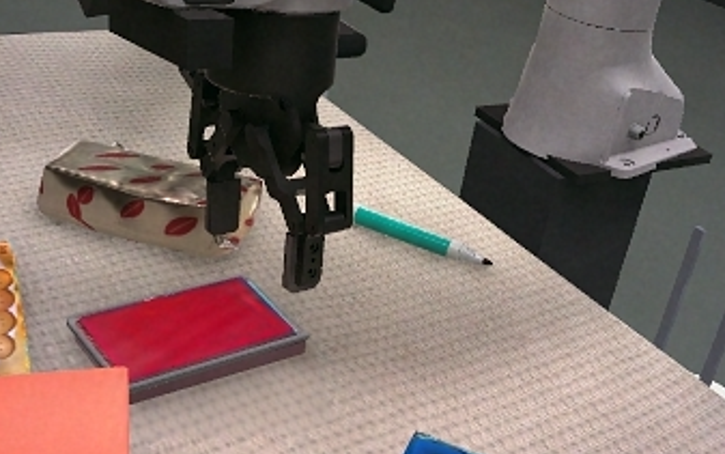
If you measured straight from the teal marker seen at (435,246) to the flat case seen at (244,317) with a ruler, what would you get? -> Close to 0.19 meters.
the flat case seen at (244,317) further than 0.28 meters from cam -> Yes
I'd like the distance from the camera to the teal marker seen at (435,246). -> Depth: 0.74 meters.
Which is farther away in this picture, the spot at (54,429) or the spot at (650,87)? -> The spot at (650,87), by depth.
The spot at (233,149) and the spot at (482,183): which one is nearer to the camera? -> Looks like the spot at (233,149).
